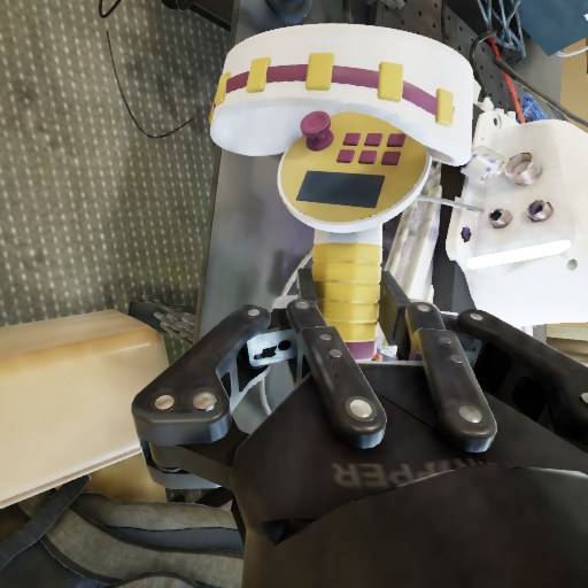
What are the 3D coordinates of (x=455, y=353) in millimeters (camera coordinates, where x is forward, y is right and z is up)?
(95, 46, -17)

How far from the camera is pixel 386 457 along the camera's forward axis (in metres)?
0.073

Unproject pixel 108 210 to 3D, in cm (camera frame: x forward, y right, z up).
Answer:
(82.2, -45.7, 20.5)

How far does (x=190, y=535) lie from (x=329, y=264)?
516 millimetres

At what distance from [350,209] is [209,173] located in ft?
2.986

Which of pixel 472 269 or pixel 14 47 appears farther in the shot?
pixel 14 47

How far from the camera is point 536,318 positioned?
0.305 m

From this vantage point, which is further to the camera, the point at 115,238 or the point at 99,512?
the point at 115,238

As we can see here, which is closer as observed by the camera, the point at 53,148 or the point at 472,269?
the point at 472,269

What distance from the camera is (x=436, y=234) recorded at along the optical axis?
324 millimetres

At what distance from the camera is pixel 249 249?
28.2cm

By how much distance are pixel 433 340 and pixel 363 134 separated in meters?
0.101

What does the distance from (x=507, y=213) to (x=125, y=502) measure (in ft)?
1.876

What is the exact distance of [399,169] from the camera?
0.457ft

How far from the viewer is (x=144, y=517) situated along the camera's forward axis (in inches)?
17.69

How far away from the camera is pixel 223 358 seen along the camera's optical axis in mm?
100

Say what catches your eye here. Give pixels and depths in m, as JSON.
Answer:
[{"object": "white vr hand controller", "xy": [276, 95], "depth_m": 0.088}]

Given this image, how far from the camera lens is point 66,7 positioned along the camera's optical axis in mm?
774
